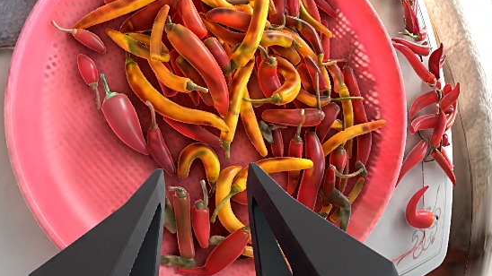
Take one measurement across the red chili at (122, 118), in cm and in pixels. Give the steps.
Real size ≈ 7.1 cm
Endpoints: (100, 74), (139, 152)
Size in pixels = √((139 − 100)² + (152 − 74)²) = 87 px
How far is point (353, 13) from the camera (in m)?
0.246
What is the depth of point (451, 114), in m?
0.268
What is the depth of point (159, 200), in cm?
9.9
